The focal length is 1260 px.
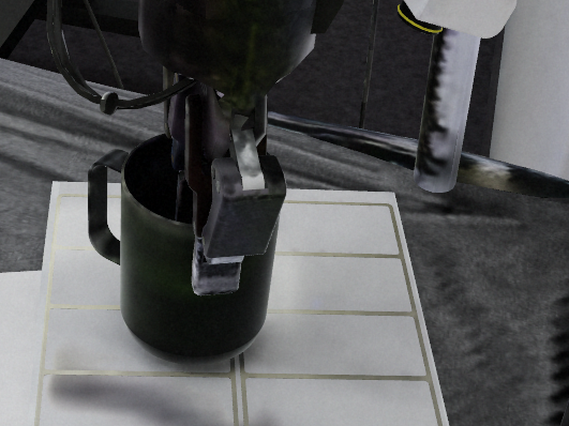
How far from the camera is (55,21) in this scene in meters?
0.55

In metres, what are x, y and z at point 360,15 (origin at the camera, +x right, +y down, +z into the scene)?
(0.147, -0.383, 2.455)

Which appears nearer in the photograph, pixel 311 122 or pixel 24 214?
pixel 24 214

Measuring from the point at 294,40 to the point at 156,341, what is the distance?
20.8 centimetres

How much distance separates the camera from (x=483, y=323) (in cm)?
73.0

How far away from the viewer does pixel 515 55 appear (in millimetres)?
1828

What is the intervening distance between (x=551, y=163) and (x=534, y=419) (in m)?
0.46

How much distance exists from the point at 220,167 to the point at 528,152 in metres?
0.85

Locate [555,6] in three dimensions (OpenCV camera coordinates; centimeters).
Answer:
(28.9, -22.0, 135.9)

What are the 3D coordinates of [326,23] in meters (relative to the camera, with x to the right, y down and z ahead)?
(0.017, -0.079, 0.527)

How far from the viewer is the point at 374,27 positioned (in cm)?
104.9

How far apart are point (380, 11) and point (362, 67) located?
21.9 cm

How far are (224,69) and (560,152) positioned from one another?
590mm

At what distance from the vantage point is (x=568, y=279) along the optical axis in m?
0.77

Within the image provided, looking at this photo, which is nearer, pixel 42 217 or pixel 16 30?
pixel 42 217

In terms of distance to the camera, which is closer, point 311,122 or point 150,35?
point 150,35

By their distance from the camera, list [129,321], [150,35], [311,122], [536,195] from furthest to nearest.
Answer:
[311,122] > [536,195] > [129,321] > [150,35]

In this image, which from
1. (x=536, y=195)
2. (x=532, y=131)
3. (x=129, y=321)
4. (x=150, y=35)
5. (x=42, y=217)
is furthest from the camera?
(x=532, y=131)

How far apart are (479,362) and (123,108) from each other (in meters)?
0.28

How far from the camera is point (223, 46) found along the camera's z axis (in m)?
0.50

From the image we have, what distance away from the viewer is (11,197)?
30.75 inches

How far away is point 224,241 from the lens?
54.2 cm

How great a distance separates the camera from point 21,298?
27.77 inches
